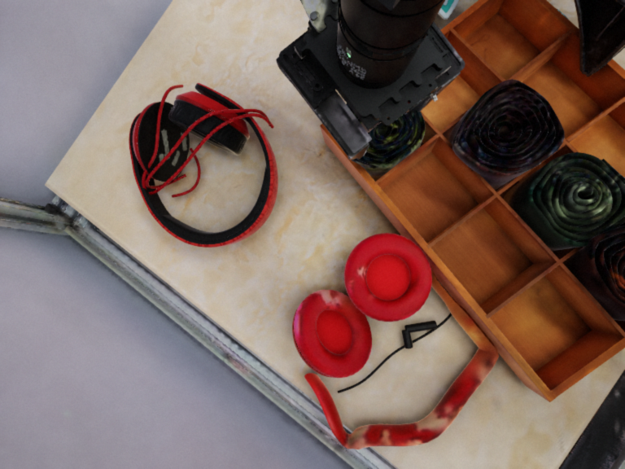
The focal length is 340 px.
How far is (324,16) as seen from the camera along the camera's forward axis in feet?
0.847

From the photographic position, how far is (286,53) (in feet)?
0.902

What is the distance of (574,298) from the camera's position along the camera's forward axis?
340 mm

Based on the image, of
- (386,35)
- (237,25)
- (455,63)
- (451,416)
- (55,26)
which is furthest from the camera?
(237,25)

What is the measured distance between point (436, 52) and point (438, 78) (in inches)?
0.92

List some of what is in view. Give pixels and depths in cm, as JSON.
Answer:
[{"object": "red headphones", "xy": [381, 290], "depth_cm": 35.2}, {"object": "dark rolled cloth", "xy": [502, 143], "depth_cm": 32.4}]

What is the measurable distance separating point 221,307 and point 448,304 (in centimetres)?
26.3

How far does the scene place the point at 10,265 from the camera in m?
0.383

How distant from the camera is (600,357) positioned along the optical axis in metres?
0.308

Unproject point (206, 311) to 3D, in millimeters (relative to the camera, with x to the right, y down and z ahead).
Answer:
(-131, 95, 421)

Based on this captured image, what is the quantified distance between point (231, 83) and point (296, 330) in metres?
0.331

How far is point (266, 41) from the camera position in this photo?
45.5 centimetres

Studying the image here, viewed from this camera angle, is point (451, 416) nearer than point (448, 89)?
Yes

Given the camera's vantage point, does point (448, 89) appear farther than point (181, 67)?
No

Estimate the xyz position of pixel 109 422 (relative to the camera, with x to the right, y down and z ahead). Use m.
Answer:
(-0.164, 0.152, 0.276)

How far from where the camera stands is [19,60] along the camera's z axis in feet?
1.230

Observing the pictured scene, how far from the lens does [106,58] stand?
0.453 meters

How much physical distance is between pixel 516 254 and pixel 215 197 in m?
0.359
